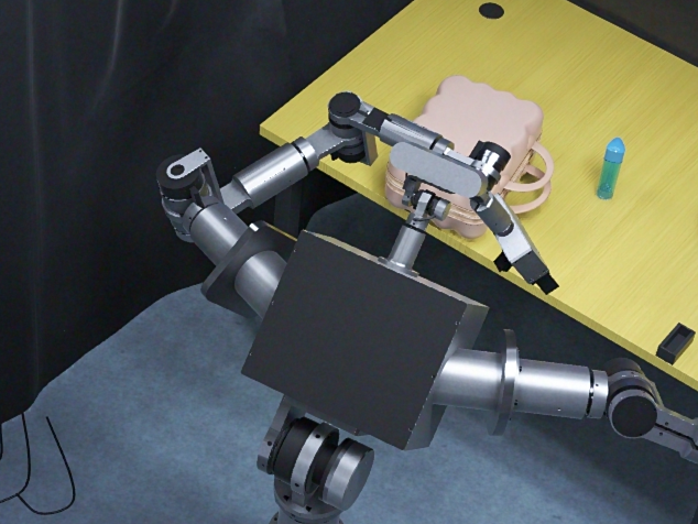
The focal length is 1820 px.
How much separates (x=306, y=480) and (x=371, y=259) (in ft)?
1.178

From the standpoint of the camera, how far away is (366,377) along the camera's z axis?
2776 millimetres

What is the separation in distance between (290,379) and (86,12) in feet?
3.457

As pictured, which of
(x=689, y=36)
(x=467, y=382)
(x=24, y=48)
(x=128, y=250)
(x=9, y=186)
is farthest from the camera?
(x=128, y=250)

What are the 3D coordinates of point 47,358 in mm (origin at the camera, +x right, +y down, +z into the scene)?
(-674, 216, 4076)

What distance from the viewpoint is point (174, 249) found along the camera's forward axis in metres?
4.269

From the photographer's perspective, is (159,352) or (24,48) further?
(159,352)

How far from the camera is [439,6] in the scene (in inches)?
157.85

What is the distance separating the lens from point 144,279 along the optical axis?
4.251 m

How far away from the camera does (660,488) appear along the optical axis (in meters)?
4.079

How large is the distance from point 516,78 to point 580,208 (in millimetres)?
393

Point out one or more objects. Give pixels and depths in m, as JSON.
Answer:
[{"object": "translucent bottle", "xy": [606, 175], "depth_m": 3.584}]

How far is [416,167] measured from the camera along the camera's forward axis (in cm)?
283.5

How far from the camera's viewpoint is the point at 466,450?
4.107m

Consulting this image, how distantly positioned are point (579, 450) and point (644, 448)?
15.2 cm

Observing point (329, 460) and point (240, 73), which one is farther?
point (240, 73)

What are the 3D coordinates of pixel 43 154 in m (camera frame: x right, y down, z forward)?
(-0.611, -0.215, 3.643)

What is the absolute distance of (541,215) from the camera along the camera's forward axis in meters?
3.588
